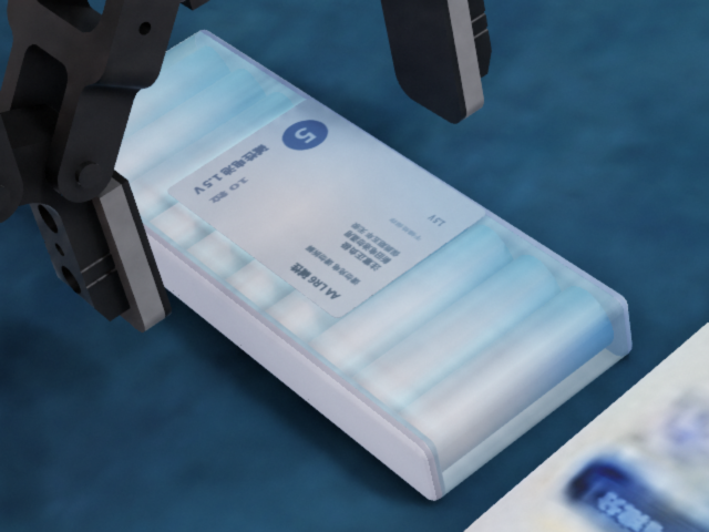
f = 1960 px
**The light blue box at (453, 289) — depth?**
0.39 m

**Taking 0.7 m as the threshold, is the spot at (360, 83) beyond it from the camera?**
no

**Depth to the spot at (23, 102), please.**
0.37 m

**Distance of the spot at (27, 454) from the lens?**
0.40 m

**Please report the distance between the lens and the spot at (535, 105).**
0.46 m

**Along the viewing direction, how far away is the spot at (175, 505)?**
0.38 m

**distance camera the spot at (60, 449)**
0.40 m

